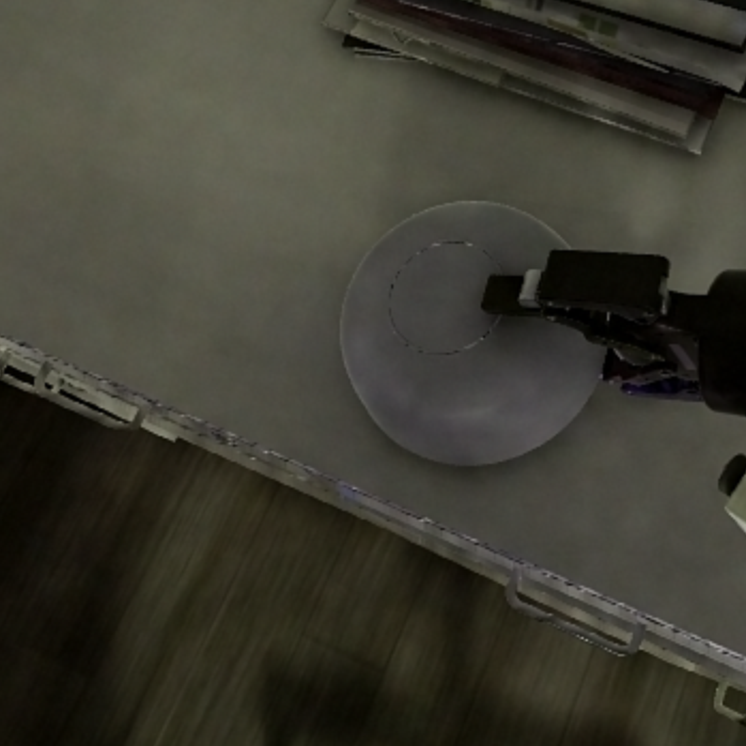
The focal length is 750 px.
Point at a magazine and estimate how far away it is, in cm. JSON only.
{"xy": [657, 114], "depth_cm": 53.2}
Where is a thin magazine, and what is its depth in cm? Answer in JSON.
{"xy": [458, 7], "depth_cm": 55.4}
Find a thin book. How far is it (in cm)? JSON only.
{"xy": [614, 30], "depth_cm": 53.0}
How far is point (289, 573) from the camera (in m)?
1.316
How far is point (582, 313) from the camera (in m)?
0.393
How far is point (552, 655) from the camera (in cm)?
125.0
